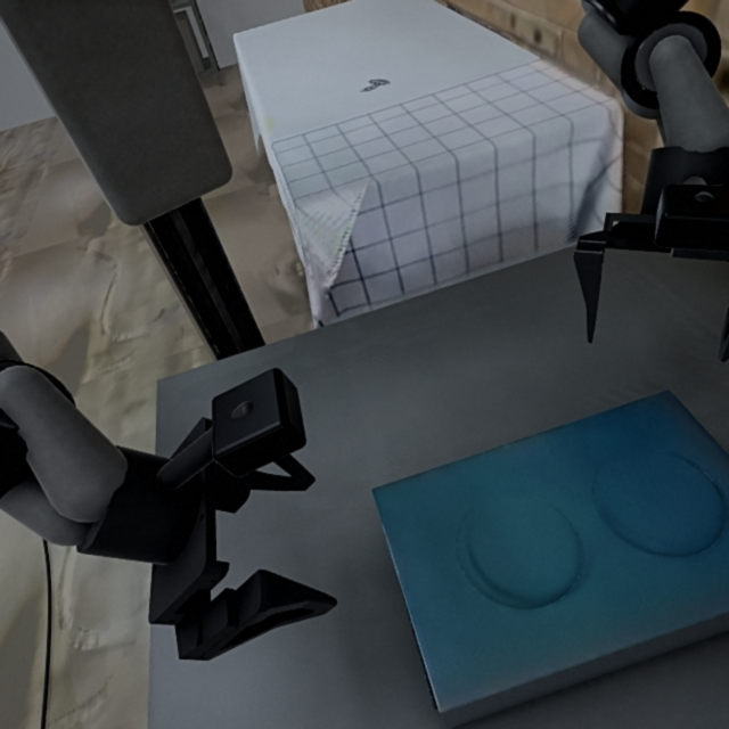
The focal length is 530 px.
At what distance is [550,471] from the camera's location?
15.22 inches

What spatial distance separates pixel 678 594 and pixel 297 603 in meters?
0.226

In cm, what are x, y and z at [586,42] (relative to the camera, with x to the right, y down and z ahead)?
(15.8, -22.9, 37.8)

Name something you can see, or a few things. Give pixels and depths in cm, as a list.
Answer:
- teal drawer box (646,496): 36.2 cm

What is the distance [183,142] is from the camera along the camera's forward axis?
675 millimetres

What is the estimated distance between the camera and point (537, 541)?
0.355 m

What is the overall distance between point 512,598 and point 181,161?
0.632m

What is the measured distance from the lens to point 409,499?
1.289 feet

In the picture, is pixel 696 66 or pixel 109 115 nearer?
pixel 696 66

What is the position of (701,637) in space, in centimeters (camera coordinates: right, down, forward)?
(22.1, 17.9, 34.8)

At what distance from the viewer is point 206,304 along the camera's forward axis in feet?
3.171

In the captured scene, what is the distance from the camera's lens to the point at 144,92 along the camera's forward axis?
0.621 m

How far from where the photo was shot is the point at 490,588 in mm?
342

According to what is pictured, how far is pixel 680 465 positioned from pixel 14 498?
41.1 cm

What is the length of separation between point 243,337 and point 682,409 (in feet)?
2.676

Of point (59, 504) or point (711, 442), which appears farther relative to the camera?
point (711, 442)

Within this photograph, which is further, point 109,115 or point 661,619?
point 109,115

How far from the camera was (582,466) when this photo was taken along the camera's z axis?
38.4 cm
